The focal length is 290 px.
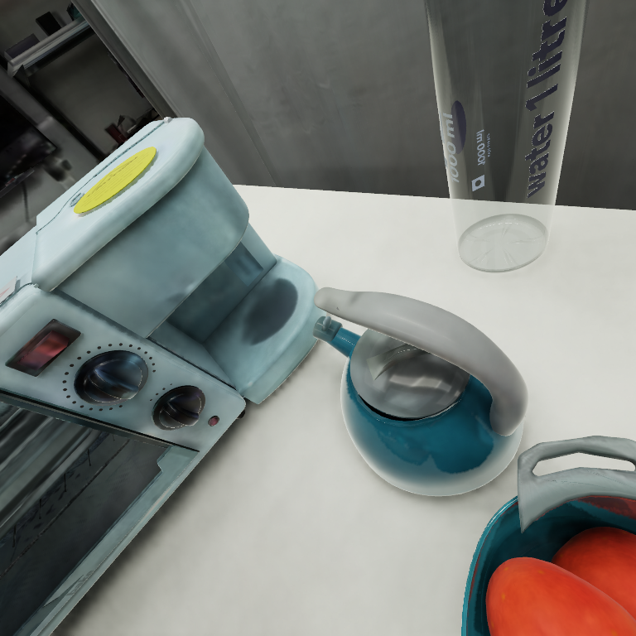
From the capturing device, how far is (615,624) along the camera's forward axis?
8.9 centimetres

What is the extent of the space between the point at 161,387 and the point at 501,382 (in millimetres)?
207

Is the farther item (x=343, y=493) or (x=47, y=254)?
(x=343, y=493)

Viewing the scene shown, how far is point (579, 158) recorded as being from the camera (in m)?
0.599

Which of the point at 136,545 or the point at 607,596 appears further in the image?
the point at 136,545

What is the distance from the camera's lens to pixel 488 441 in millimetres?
160

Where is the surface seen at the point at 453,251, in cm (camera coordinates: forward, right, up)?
(30.2, 14.0, 6.9)

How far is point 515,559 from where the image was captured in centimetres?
11.6

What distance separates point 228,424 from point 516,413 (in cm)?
21.9

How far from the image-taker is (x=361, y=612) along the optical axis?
180 mm

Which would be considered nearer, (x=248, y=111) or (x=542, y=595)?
(x=542, y=595)

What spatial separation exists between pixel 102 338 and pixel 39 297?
0.036 metres

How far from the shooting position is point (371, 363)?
0.590 ft

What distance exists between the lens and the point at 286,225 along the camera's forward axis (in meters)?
0.482

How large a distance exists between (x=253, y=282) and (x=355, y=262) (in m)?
0.125

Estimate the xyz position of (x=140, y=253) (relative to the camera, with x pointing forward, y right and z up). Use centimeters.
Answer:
(16.9, -10.3, 3.7)

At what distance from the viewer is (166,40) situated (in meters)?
0.982

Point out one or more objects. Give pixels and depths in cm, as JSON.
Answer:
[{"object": "clear water bottle", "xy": [497, 176], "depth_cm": 19.2}, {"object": "teal kettle", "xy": [462, 449], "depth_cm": 15.9}]
